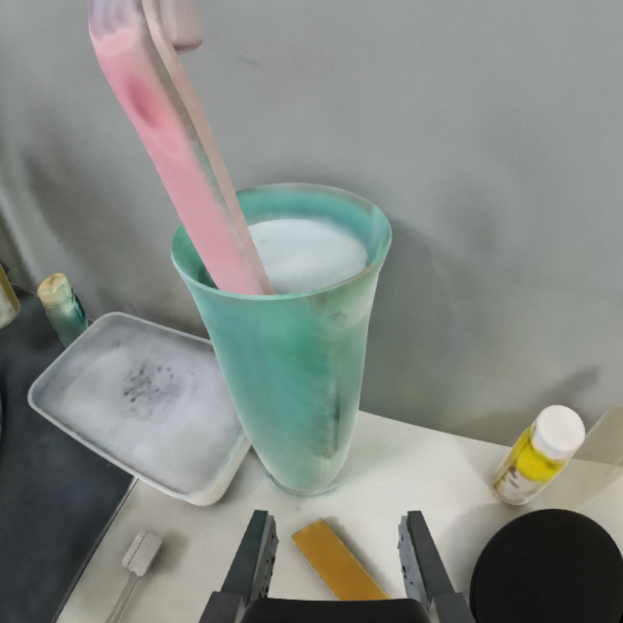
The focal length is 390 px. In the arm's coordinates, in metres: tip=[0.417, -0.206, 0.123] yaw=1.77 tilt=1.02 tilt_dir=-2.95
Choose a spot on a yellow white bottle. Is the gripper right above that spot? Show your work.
Yellow white bottle: pixel (526, 472)
Spot straight below the gripper: (336, 578)
Error right in the picture ≈ 0.109 m
Error up in the picture ≈ 0.046 m
Picture right, in the arm's axes = (cos(yaw), sin(yaw)) = (cos(1.77), sin(1.77)) = (-0.198, 0.980)
Picture up, in the arm's axes = (-sin(yaw), cos(yaw)) = (-0.980, -0.198)
Move = error right × picture right + error up × picture up = 0.109 × (-0.198, 0.980) + 0.046 × (-0.980, -0.198) = (-0.067, 0.098) m
Goal = tip + move = (0.417, -0.206) + (-0.067, 0.098) = (0.350, -0.108) m
Length of the move = √((-0.067)² + 0.098²) = 0.119 m
Lined up (within 0.02 m)? 0.119 ≥ 0.02, so no
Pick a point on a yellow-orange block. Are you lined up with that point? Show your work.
Yellow-orange block: pixel (335, 565)
Spot straight below the gripper: (336, 578)
Error right in the picture ≈ 0.000 m
Error up in the picture ≈ 0.008 m
Picture right, in the arm's axes = (cos(yaw), sin(yaw)) = (cos(1.77), sin(1.77)) = (-0.198, 0.980)
Picture up, in the arm's axes = (-sin(yaw), cos(yaw)) = (-0.980, -0.198)
Move = error right × picture right + error up × picture up = 0.000 × (-0.198, 0.980) + 0.008 × (-0.980, -0.198) = (-0.008, -0.002) m
Goal = tip + move = (0.417, -0.206) + (-0.008, -0.002) = (0.409, -0.208) m
Length of the move = √((-0.008)² + (-0.002)²) = 0.008 m
Lined up (within 0.02 m)? 0.008 < 0.02, so yes
